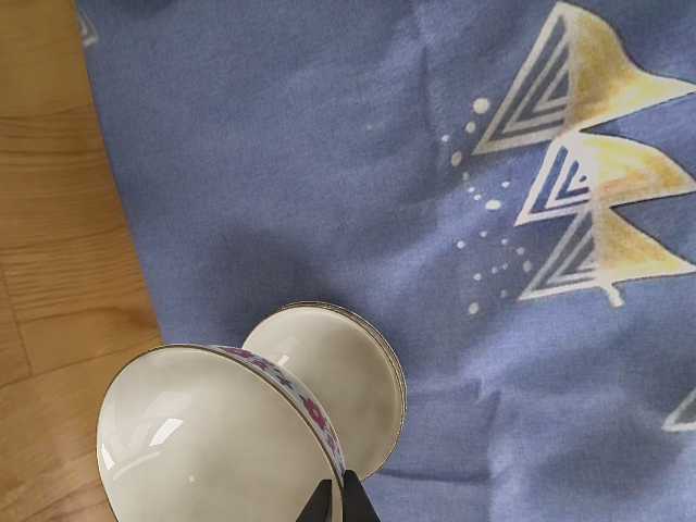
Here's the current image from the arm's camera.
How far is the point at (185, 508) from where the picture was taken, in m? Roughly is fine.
I'd say 0.14 m.
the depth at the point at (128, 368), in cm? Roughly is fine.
I'd estimate 11 cm.
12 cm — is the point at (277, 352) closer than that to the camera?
no
